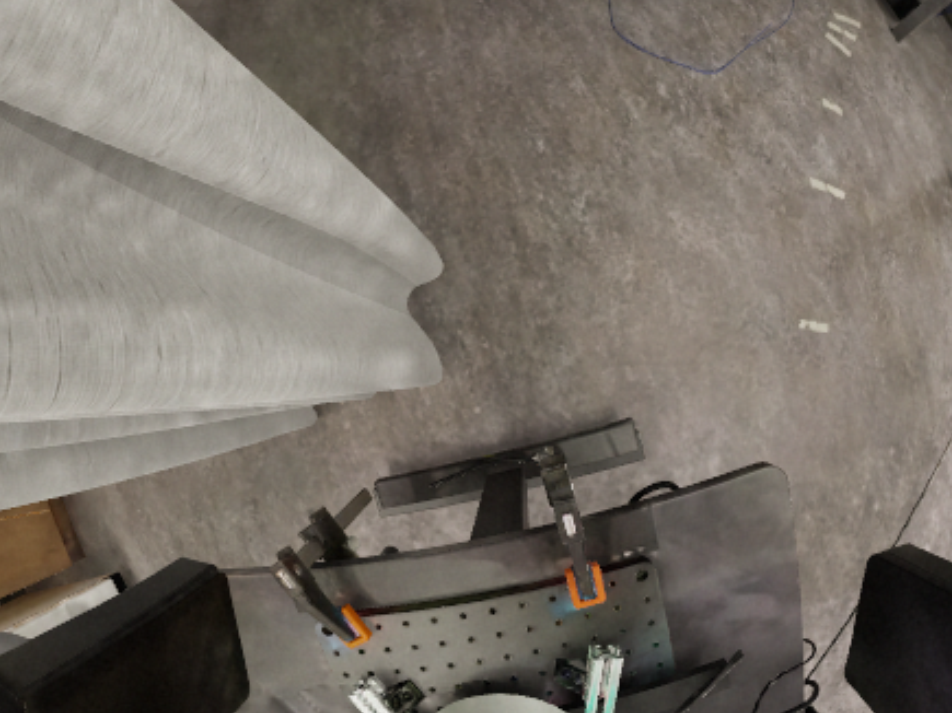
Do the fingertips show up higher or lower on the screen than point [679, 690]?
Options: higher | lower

higher

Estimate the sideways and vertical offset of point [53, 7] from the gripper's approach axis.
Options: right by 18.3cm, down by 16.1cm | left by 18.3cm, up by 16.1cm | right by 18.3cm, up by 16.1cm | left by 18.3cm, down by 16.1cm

left by 18.3cm, up by 16.1cm

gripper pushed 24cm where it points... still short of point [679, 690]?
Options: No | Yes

Yes

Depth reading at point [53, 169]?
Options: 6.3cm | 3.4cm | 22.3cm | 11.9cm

22.3cm

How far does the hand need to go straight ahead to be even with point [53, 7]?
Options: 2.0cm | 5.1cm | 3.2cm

3.2cm

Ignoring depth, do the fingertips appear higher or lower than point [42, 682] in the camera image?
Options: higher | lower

higher

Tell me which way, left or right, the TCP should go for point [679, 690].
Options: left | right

right

